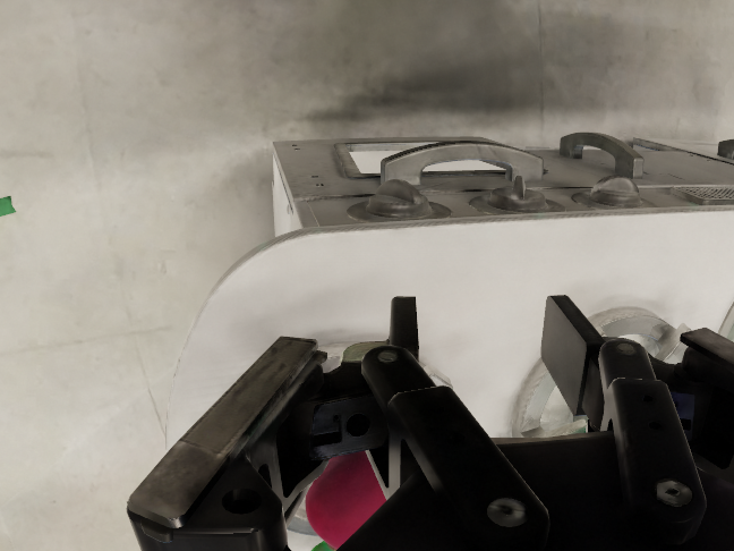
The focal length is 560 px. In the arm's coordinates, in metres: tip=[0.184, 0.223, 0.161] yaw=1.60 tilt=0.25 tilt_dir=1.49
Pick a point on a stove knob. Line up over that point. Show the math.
Stove knob: pixel (403, 194)
Where the gripper would land: (391, 228)
Offset right in the picture ~ 0.018 m
Offset up in the picture ~ 0.005 m
Picture right, in the arm's axes = (cos(yaw), sin(yaw)) = (cos(1.60), sin(1.60)) = (-0.029, 1.000)
Picture up, in the arm's axes = (-sin(yaw), cos(yaw)) = (-1.000, -0.029)
Move = offset right * picture right + offset up * picture up = 0.018 * (-0.029, 1.000) + 0.005 * (-1.000, -0.029) = (-0.006, 0.018) m
New position = tip + move = (0.184, 0.223) + (-0.006, 0.018) = (0.178, 0.241) m
Distance to move = sqrt((-0.006)**2 + 0.018**2) = 0.019 m
Lined up already (within 0.02 m)? 0.019 < 0.02, so yes
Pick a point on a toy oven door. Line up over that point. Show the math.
Toy oven door: pixel (296, 159)
Where the gripper would land: (391, 228)
Offset right in the picture ~ -0.023 m
Offset up in the picture ~ -0.004 m
Picture right, in the arm's axes = (cos(yaw), sin(yaw)) = (cos(1.60), sin(1.60)) = (-0.029, 1.000)
Picture up, in the arm's axes = (-sin(yaw), cos(yaw)) = (-1.000, -0.029)
Move = offset right * picture right + offset up * picture up = -0.023 * (-0.029, 1.000) + (-0.004) * (-1.000, -0.029) = (0.005, -0.023) m
New position = tip + move = (0.184, 0.223) + (0.005, -0.023) = (0.189, 0.200) m
Distance to move = sqrt(0.005**2 + (-0.023)**2) = 0.024 m
Lined up already (within 0.02 m)? 0.024 >= 0.02, so no
